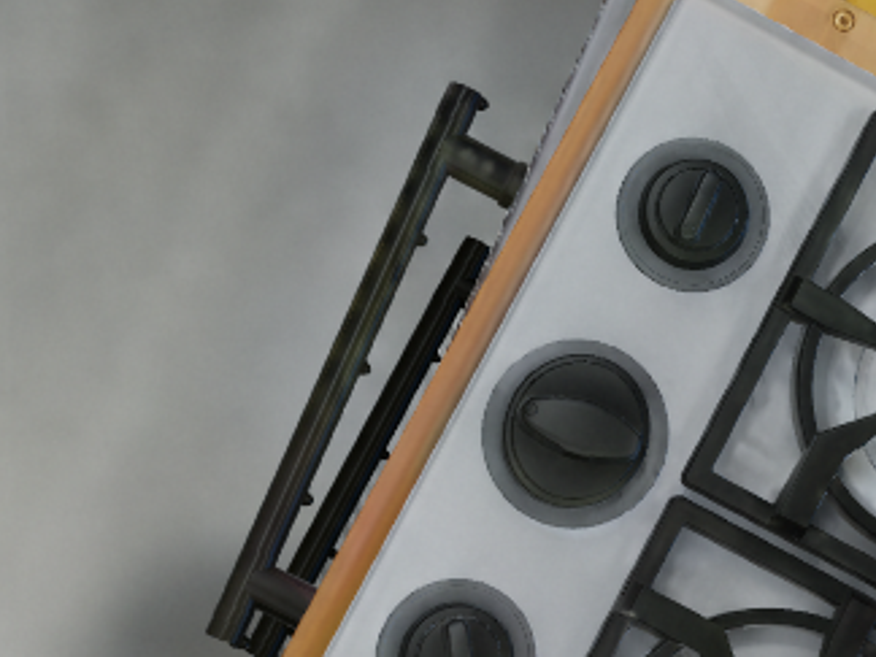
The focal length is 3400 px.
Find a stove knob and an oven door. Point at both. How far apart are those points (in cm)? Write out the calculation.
Stove knob: pixel (585, 458), depth ≈ 105.3 cm
Oven door: pixel (236, 612), depth ≈ 111.9 cm
Offset across the image ≈ 13.2 cm
Depth offset = 111.9 - 105.3 = 6.6 cm
Total distance = √(offset across the image² + depth offset²) = √(13.2² + 6.6²) = 14.8 cm
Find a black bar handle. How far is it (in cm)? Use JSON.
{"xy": [355, 482], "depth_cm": 146.7}
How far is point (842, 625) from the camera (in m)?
1.055
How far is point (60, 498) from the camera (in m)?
1.613
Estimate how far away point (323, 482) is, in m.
1.633
